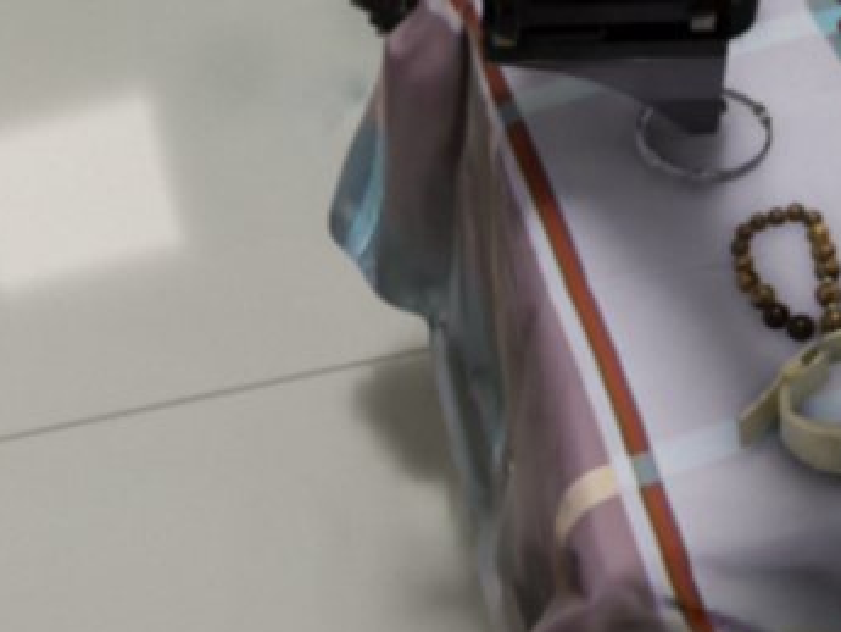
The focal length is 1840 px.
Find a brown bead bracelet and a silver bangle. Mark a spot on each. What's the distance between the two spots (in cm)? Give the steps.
Brown bead bracelet: pixel (822, 252), depth ≈ 78.5 cm
Silver bangle: pixel (698, 176), depth ≈ 82.3 cm
Gap in the image plane ≈ 5.7 cm
Depth gap = 82.3 - 78.5 = 3.8 cm
Distance = √(gap in the image plane² + depth gap²) = √(5.7² + 3.8²) = 6.9 cm
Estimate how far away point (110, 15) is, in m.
1.555
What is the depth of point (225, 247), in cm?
140.0
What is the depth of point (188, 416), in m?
1.324
